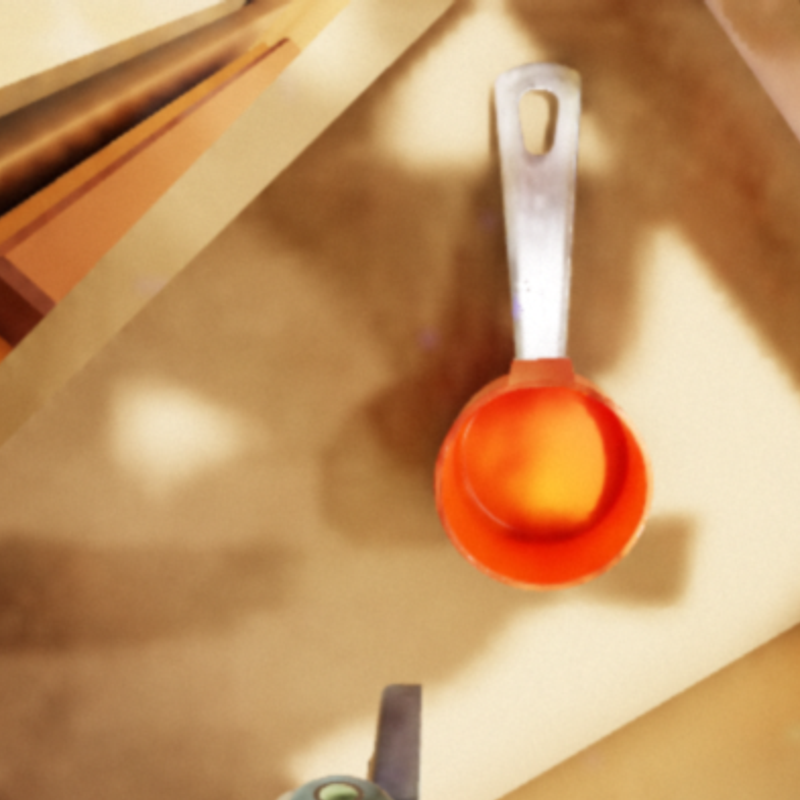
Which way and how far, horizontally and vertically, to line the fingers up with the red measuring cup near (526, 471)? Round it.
Slide 1 centimeter left and 2 centimeters up.
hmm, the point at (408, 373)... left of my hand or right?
Left, as far as I can tell.
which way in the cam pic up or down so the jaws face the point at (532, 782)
Move down in the image.
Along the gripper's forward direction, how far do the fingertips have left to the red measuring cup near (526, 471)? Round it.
The red measuring cup near (526, 471): 12 centimeters.
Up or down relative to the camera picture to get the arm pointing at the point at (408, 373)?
Nudge it up.
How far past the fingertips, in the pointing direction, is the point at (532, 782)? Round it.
Approximately 16 centimeters.
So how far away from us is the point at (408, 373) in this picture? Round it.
Its depth is about 27 centimeters.
